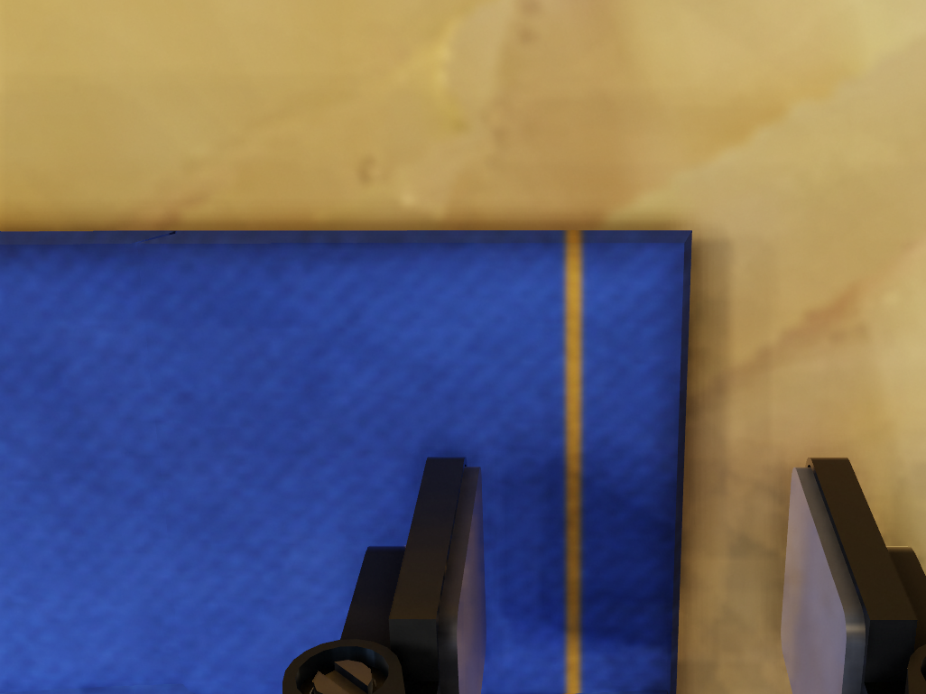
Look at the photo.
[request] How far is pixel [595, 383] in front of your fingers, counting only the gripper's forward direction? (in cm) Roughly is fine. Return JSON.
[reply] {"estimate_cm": 1}
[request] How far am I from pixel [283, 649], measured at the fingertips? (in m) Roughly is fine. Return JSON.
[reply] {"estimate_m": 0.06}
